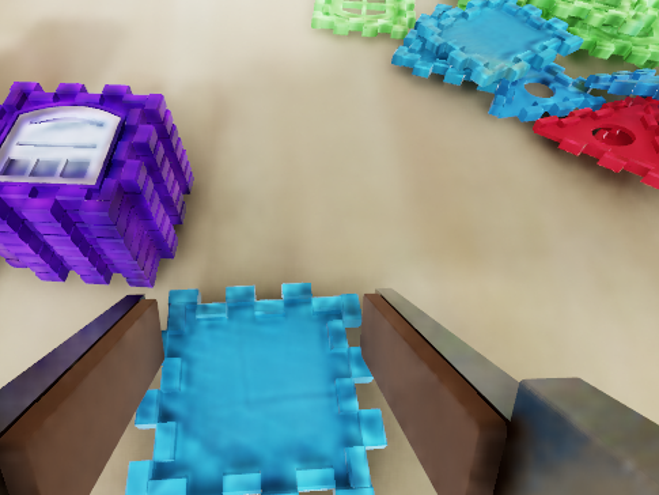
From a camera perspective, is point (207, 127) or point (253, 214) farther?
point (207, 127)

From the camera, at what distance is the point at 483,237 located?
0.449 ft

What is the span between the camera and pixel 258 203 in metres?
0.134

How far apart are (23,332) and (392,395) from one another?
0.353ft

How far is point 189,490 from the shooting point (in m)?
0.061

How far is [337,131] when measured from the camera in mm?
162

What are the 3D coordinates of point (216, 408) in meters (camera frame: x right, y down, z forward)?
(-0.026, 0.036, 0.072)

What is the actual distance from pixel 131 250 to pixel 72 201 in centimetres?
1.8

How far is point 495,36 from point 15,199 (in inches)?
7.96

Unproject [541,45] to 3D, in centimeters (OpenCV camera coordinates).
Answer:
(8.6, -8.2, 18.5)

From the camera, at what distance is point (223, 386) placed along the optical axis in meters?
0.075

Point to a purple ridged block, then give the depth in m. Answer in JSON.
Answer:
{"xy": [155, 242], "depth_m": 0.108}

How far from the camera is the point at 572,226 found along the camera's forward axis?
145mm

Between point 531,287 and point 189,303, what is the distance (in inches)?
4.24

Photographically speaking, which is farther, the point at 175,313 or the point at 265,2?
the point at 265,2

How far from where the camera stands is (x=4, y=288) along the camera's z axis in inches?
3.93

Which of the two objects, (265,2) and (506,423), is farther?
(265,2)

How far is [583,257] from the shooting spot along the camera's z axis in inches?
5.37
